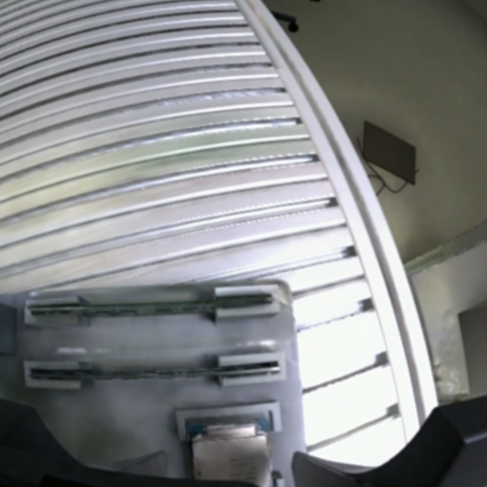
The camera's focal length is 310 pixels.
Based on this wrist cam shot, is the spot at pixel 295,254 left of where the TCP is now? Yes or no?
No.

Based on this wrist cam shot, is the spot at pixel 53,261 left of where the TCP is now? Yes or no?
Yes.

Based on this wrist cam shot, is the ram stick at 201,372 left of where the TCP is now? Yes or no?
Yes.

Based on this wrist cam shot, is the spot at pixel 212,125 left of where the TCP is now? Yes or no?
Yes.

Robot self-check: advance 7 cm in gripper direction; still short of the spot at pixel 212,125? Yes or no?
Yes.

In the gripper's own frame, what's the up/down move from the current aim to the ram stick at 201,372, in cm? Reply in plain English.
That's 3 cm up, gripper frame.

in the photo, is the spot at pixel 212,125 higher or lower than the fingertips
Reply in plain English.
The spot at pixel 212,125 is higher in the photo.

